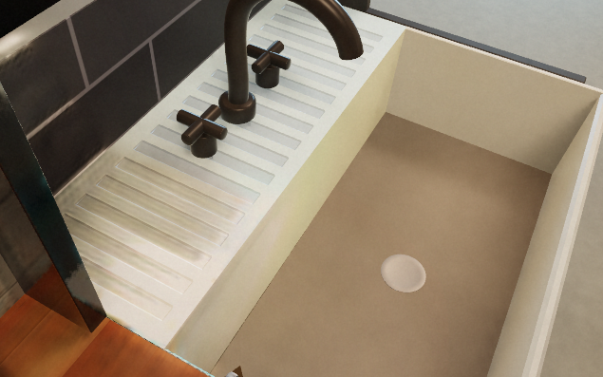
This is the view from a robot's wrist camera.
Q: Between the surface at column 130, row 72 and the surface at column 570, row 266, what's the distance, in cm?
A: About 89.1 cm apart.
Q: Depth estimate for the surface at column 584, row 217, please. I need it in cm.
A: Estimated at 107.1 cm.
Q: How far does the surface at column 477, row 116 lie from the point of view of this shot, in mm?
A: 501 mm or so.
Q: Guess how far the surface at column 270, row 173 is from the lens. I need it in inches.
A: That's 14.0 in.
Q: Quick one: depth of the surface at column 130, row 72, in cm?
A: About 35.1 cm.
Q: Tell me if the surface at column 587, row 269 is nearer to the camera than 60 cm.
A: no
